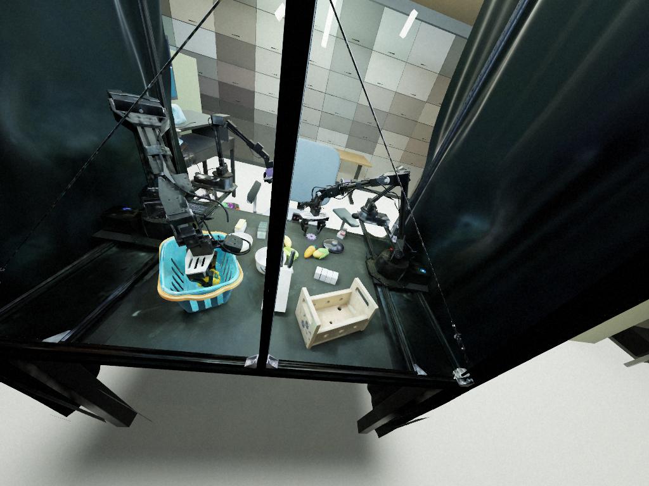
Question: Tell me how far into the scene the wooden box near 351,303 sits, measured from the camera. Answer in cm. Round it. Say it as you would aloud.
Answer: sixty-seven centimetres

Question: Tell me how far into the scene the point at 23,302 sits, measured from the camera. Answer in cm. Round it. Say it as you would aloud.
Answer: forty-seven centimetres

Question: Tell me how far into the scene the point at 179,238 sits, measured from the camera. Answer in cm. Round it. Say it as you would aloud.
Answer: forty-five centimetres

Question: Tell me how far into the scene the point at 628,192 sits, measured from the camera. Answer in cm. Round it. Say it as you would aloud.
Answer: thirty-five centimetres

